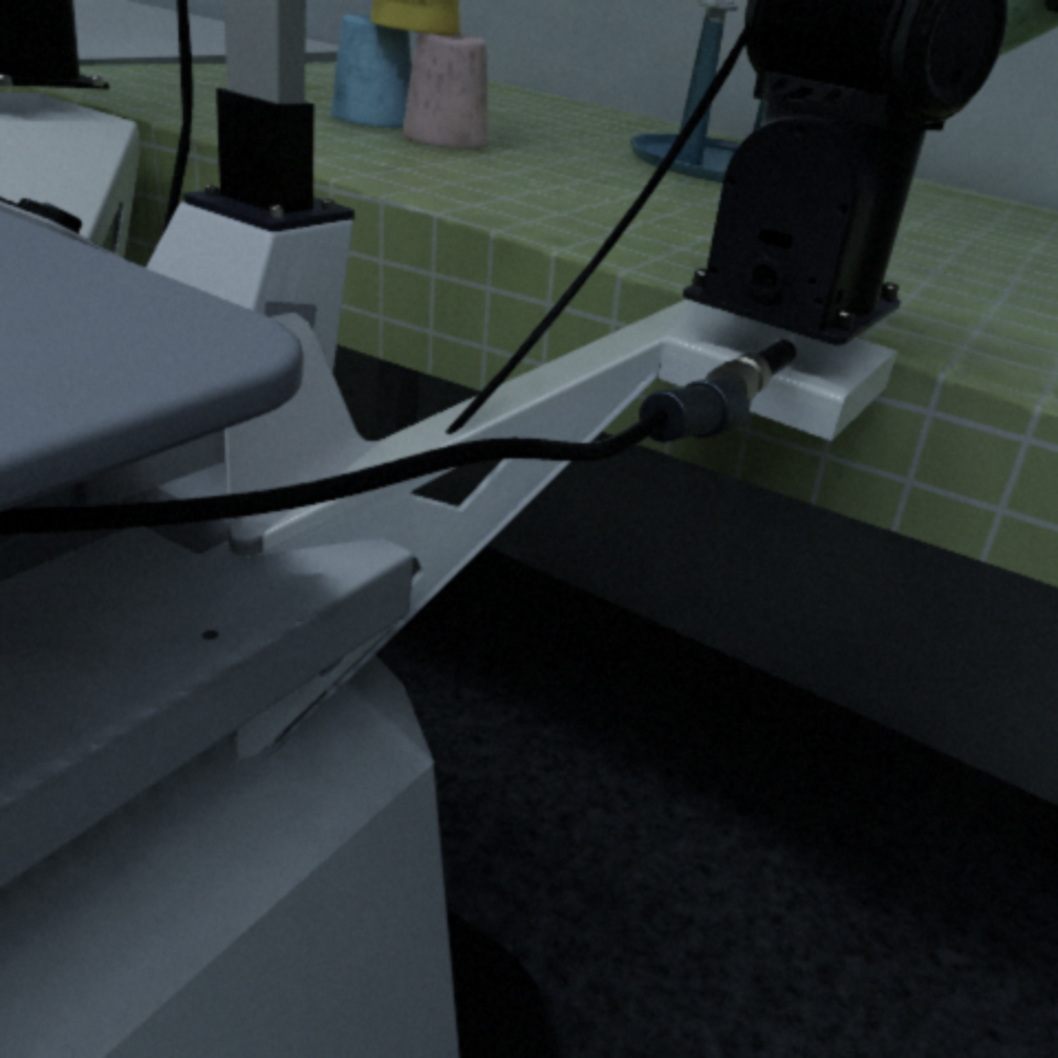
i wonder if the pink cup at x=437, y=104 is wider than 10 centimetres Nope.
